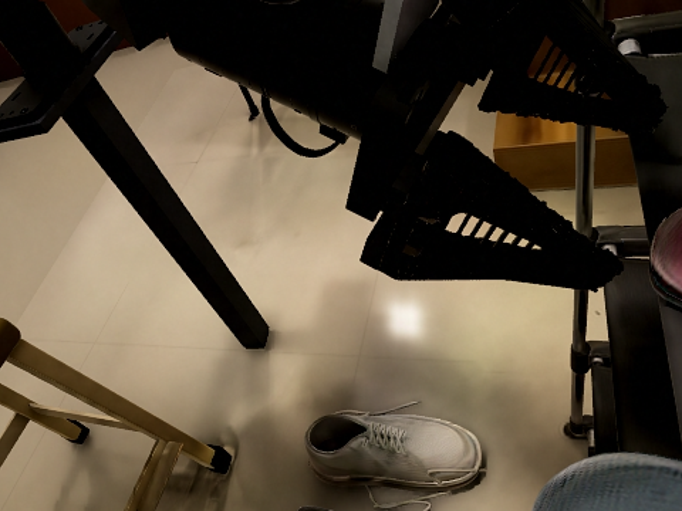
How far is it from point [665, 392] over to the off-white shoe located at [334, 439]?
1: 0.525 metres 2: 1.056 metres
1
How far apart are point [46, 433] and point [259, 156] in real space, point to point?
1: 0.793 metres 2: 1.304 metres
1
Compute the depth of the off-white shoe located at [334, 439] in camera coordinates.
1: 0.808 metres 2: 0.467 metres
1
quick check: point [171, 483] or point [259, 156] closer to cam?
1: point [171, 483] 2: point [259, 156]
1
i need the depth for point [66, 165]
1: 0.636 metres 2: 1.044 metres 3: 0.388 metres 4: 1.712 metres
4
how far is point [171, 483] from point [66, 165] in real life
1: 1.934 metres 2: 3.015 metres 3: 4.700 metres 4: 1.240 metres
4
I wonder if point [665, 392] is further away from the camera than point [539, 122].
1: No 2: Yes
1
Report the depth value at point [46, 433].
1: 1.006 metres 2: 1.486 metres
1
